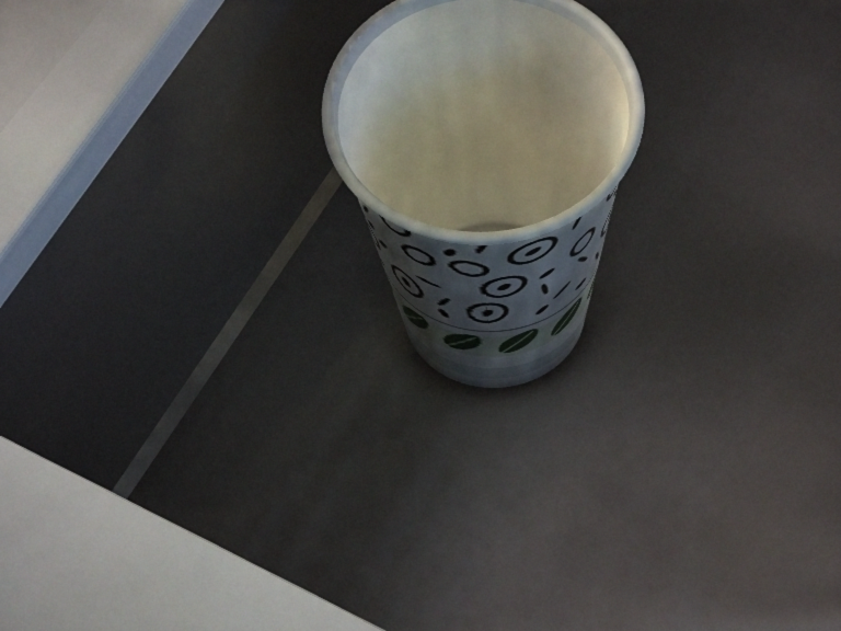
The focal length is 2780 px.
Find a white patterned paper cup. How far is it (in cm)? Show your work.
Location: (526, 101)
Opposite edges: (353, 193), (616, 193)
Size in pixels = 616 - 353 = 263 px
True size ~ 7.1 cm
Distance = focal length * true size / size in pixels = 2780 * 7.1 / 263 = 75.0 cm
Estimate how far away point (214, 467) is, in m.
0.847
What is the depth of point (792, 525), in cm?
82.9
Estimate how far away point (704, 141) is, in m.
0.899
